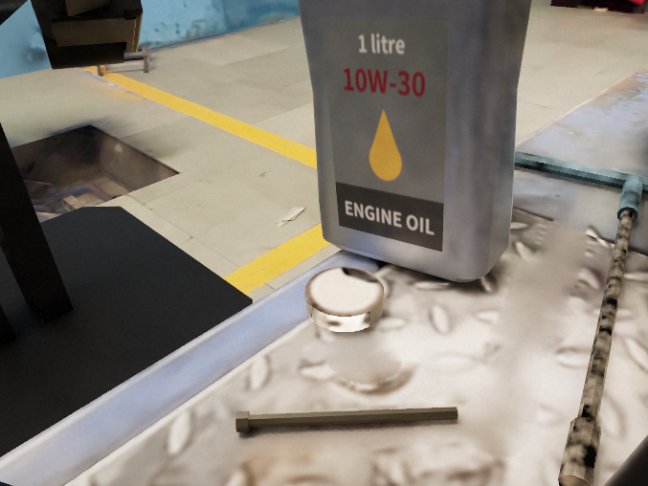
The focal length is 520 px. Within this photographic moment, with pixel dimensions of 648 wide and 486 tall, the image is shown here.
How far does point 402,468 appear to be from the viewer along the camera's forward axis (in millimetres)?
210

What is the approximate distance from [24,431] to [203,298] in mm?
330

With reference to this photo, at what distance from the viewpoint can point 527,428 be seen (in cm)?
22.4

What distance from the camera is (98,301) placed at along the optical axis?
915 millimetres

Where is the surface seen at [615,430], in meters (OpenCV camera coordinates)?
(0.126, 0.081, 0.222)

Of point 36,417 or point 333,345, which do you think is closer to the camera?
point 333,345

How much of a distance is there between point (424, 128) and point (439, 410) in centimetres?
13.5

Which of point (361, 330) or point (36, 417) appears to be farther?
point (36, 417)

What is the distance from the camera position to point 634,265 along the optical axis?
12.58 inches

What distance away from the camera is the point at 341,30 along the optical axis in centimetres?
26.4

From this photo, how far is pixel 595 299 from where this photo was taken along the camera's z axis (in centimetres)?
29.4

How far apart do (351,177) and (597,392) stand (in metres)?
0.17

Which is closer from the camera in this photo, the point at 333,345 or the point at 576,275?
the point at 333,345

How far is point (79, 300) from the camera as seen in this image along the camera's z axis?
91.8cm

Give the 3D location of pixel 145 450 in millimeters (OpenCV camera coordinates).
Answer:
(-76, 88, 220)

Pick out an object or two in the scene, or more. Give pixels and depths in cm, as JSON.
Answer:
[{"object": "grey oil bottle", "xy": [420, 144], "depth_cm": 26.7}, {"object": "long thin bolt", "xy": [263, 420], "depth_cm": 22.3}, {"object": "round disc", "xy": [362, 292], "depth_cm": 28.4}]

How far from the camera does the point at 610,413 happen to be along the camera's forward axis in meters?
0.23

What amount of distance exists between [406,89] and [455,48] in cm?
3.2
